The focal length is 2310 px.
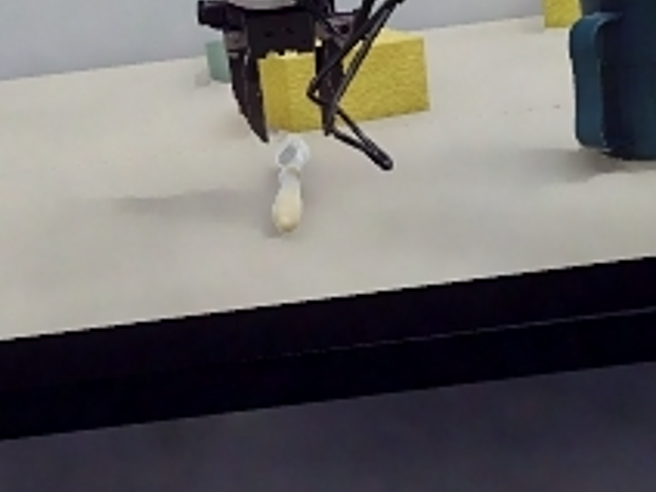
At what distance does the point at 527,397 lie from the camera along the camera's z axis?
197.7 cm

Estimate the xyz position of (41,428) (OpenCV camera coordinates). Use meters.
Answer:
(-0.149, 0.095, 1.202)

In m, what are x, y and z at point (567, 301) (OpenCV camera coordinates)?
(0.113, 0.026, 1.105)

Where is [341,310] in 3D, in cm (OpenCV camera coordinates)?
(0.6, 3.1, 109.0)

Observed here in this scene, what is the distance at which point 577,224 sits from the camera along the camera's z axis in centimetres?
118.2

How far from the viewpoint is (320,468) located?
6.445 ft

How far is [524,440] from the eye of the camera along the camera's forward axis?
1985 millimetres

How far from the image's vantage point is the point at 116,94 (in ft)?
5.668

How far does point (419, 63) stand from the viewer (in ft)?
5.006

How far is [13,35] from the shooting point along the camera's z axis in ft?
6.060

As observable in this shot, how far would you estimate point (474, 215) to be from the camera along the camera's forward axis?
1.224 metres

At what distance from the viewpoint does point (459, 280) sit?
1096mm
